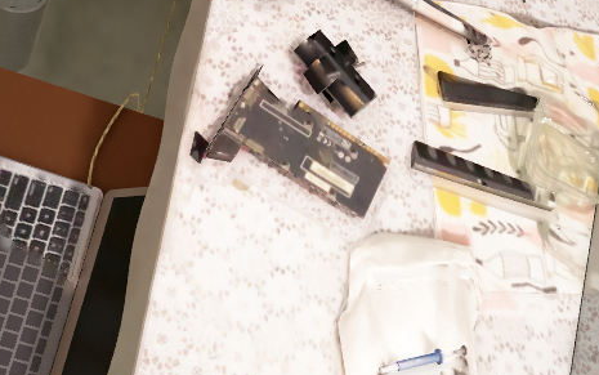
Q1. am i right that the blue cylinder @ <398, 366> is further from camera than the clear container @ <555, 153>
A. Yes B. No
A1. B.

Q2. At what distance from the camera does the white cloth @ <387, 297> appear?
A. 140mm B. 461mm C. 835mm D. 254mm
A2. C.

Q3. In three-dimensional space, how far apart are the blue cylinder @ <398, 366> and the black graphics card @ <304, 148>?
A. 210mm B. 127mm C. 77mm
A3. A.

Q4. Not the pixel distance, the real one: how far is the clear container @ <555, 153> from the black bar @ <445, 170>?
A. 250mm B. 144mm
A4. B.

